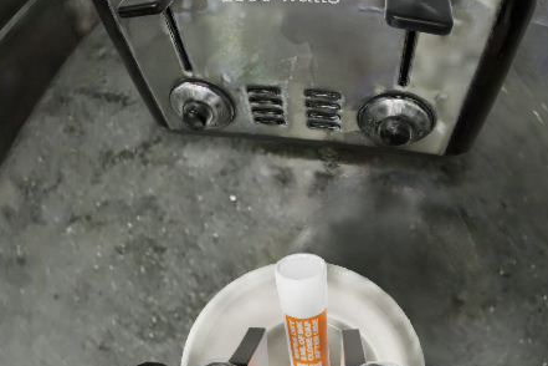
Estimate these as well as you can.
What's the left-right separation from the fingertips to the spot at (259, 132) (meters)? 0.043 meters left
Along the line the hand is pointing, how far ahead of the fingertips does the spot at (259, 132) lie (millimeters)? Roughly 132 millimeters
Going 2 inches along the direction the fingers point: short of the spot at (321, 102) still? Yes
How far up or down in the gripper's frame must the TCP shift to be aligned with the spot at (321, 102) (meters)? 0.125 meters up
